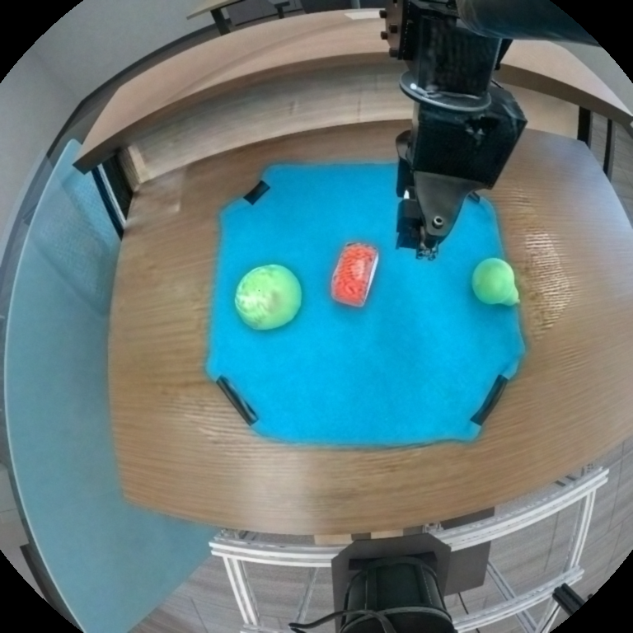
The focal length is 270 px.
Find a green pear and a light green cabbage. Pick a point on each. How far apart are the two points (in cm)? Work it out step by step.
Green pear: at (486, 283), depth ≈ 19.3 cm
Light green cabbage: at (285, 304), depth ≈ 23.1 cm
Gap across the image ≈ 16.8 cm
Depth gap = 23.1 - 19.3 = 3.8 cm
Total distance = √(gap across the image² + depth gap²) = √(16.8² + 3.8²) = 17.2 cm
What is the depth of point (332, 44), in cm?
17.0
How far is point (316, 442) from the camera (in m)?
0.220
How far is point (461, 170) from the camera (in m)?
0.105
